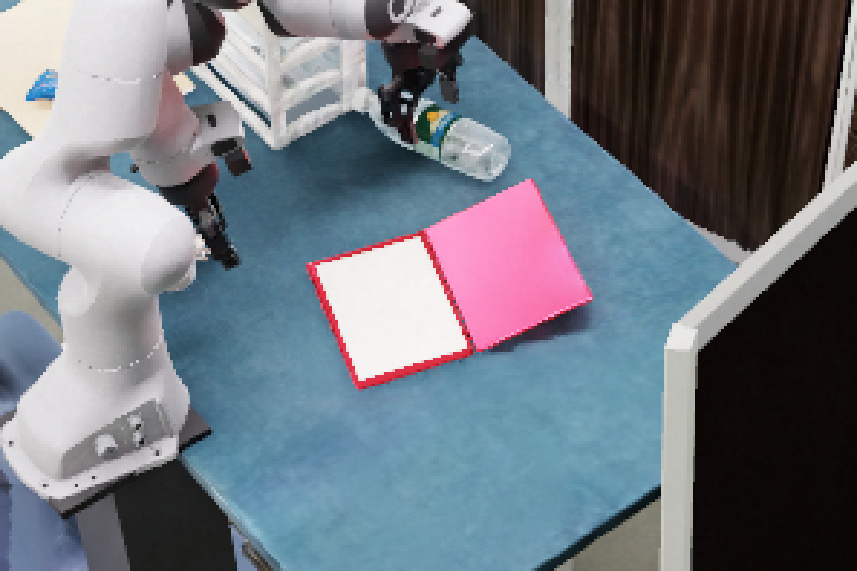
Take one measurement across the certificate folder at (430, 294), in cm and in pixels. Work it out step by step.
Real size ≈ 30.7 cm
Edge pixels: (331, 332), (565, 243)
Size in pixels = sqrt((565 - 331)^2 + (332 - 243)^2) = 250 px
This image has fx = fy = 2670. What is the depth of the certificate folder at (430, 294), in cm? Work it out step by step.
Depth = focal length * real size / size in pixels = 2670 * 30.7 / 250 = 327.9 cm
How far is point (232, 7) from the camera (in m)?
2.842
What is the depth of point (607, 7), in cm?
388.0
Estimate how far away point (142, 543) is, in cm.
322.7
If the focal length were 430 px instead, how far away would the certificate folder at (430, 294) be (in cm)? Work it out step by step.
Depth = focal length * real size / size in pixels = 430 * 30.7 / 250 = 52.8 cm
